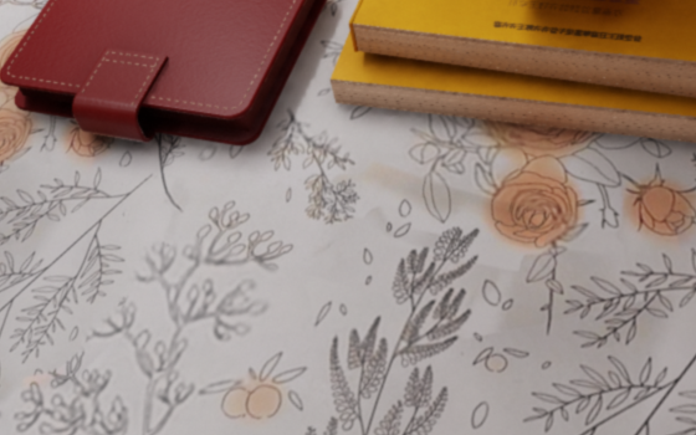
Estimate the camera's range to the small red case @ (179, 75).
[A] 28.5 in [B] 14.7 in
[B]

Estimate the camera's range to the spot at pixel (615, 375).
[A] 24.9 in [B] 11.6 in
[B]

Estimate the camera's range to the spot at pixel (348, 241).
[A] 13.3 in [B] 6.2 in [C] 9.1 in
[A]

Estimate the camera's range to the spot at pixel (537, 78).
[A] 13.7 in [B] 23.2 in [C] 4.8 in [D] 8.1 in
[A]

